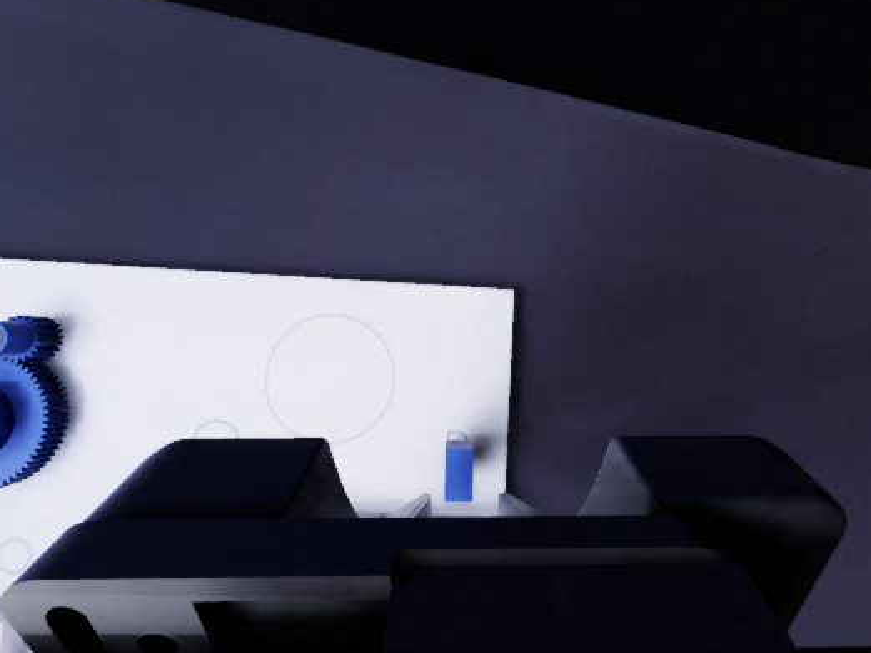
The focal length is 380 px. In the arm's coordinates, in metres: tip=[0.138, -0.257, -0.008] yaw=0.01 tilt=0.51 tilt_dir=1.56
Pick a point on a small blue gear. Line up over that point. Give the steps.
Small blue gear: at (29, 333)
Going straight down, the gripper lands at: (464, 488)
Error right in the picture ≈ -0.198 m
Error up in the picture ≈ 0.066 m
Picture right, in the arm's axes = (cos(yaw), sin(yaw)) = (cos(0.01), sin(0.01)) = (1.000, 0.010)
Picture up, in the arm's axes = (-sin(yaw), cos(yaw)) = (-0.010, 1.000)
Move = error right × picture right + error up × picture up = -0.198 × (1.000, 0.010) + 0.066 × (-0.010, 1.000) = (-0.199, 0.064) m
Target = tip + move = (0.138, -0.257) + (-0.199, 0.064) = (-0.061, -0.193) m
Length of the move = √((-0.199)² + 0.064²) = 0.209 m
Lined up to begin with (within 0.02 m)? 0.209 ≥ 0.02, so no
